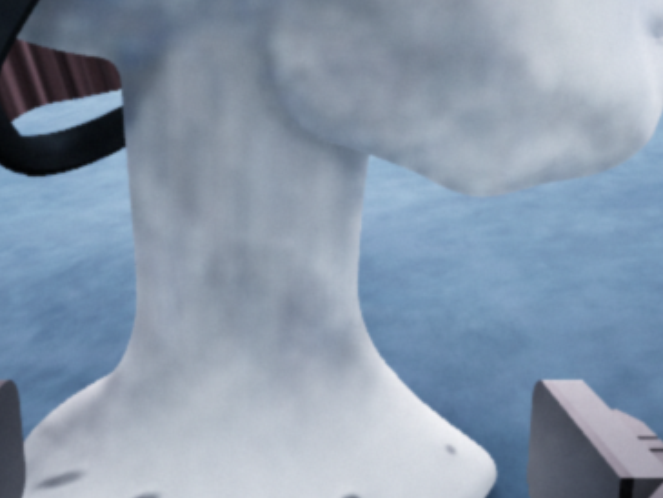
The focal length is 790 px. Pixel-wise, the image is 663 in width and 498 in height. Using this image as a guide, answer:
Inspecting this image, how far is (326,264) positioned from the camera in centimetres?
19.7

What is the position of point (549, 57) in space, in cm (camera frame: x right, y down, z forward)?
(3.9, -3.4, 14.6)

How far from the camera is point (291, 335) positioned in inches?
7.85

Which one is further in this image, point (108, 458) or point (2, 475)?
point (108, 458)

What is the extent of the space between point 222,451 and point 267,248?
0.181 ft

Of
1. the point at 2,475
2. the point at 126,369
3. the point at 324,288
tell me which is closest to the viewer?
the point at 2,475

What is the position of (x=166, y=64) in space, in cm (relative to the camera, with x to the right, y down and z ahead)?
(-3.7, -4.1, 17.6)

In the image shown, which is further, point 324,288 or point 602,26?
point 324,288

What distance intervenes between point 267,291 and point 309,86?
0.190 ft

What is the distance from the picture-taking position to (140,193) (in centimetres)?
19.9

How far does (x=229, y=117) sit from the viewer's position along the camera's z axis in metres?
0.175

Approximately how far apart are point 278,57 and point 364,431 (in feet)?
0.320

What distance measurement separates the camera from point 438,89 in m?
0.149

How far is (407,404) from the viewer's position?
0.704 ft

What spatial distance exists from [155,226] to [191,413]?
1.98 inches

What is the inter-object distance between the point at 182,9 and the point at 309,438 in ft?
0.350

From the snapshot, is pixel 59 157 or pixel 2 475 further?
pixel 59 157

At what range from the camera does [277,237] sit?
188mm

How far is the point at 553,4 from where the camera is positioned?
0.143 metres

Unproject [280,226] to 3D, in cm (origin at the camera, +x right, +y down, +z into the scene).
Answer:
(-1.2, -0.5, 18.7)

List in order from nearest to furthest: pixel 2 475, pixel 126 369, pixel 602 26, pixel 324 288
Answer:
pixel 2 475 → pixel 602 26 → pixel 324 288 → pixel 126 369

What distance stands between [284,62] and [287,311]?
2.58 inches

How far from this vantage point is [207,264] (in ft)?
0.634
